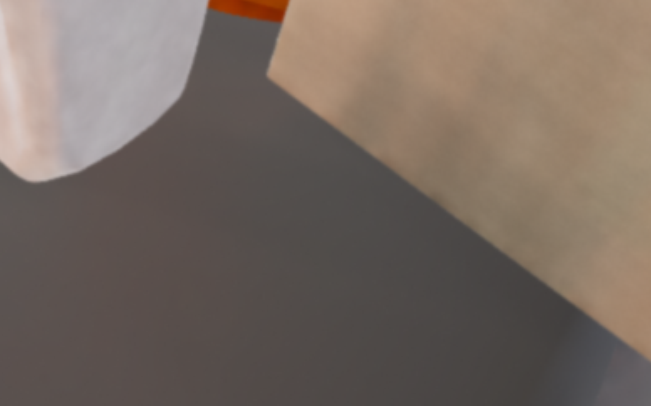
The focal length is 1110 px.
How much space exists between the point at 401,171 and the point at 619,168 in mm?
80

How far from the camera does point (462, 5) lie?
34.7 cm

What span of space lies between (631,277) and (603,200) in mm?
27

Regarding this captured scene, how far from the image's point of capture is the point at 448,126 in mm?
371

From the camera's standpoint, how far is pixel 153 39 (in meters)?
0.189

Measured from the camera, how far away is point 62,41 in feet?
0.549

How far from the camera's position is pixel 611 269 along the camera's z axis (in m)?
0.358

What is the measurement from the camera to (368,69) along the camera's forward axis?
1.249ft

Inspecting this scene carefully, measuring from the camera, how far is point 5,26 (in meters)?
0.167

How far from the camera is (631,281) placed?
14.01 inches

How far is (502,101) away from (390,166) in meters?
0.055

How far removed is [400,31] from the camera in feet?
1.200

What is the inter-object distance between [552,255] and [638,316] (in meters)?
0.032

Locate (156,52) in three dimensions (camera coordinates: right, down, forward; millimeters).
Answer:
(-30, -26, 193)

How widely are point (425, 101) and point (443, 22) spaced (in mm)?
30

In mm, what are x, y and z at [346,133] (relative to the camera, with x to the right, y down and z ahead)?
(7, -25, 400)

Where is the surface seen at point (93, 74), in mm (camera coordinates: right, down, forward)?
(-38, -21, 179)
